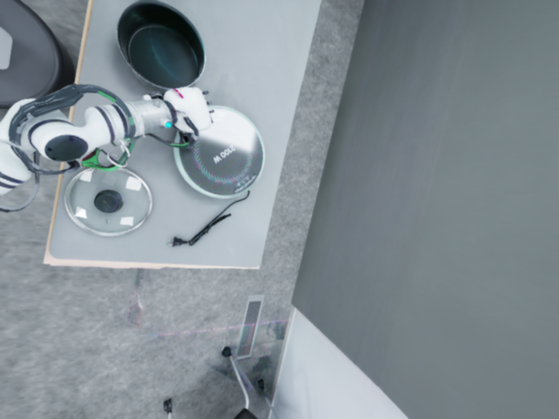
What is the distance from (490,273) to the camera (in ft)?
2.724

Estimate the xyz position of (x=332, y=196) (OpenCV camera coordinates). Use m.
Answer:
(0.420, -0.100, 1.681)

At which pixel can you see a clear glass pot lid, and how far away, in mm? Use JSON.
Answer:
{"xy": [87, 194], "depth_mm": 551}

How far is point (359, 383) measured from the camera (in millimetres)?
1253

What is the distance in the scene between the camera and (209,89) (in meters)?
0.662

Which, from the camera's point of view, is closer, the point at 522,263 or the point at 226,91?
the point at 226,91

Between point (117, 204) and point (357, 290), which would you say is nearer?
point (117, 204)

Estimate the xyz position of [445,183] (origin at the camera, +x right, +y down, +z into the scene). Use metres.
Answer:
(0.789, -0.123, 1.016)

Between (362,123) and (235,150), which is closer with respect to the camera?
(235,150)

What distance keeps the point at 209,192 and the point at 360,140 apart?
1.269m

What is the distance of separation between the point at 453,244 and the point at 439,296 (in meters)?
0.239

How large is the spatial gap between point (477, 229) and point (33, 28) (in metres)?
1.961

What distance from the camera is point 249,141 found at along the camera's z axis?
673mm

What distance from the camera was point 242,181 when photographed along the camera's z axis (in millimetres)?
683

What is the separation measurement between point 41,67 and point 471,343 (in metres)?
2.048

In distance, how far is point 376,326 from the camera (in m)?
1.190

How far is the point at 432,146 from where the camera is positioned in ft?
3.597

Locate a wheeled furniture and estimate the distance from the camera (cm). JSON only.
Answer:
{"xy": [245, 411], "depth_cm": 131.3}

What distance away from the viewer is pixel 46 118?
298 millimetres

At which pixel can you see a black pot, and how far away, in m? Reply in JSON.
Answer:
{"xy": [156, 63], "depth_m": 0.589}
